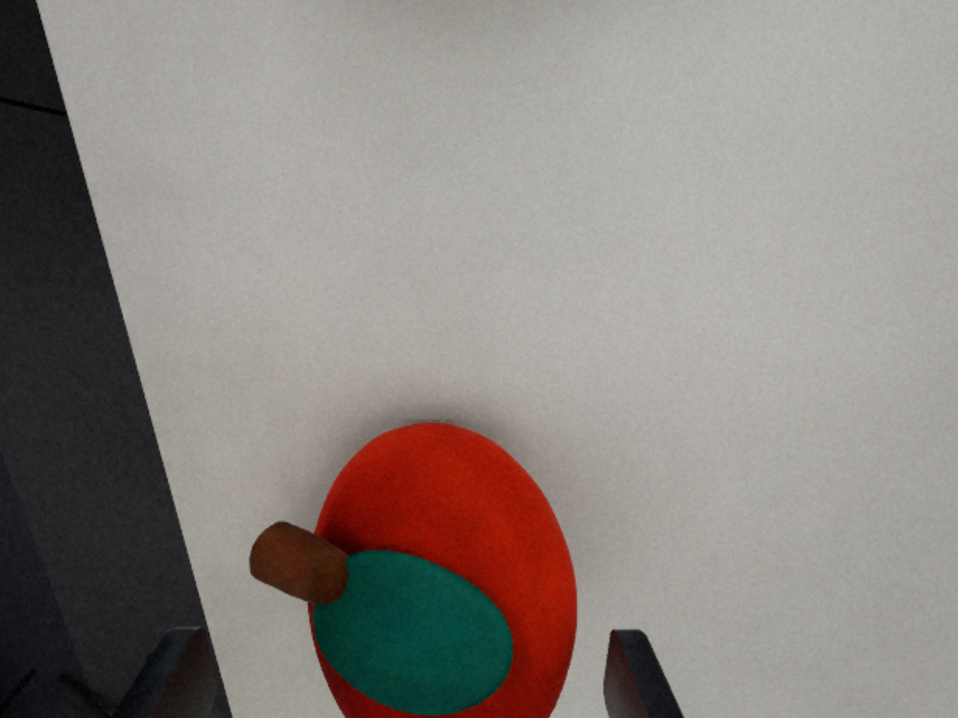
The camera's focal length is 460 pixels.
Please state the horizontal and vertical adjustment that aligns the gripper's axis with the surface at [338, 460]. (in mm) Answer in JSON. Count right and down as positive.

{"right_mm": -28, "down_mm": -11}

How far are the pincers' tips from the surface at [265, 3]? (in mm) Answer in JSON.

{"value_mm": 152}

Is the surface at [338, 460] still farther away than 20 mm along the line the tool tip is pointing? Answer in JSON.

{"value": true}

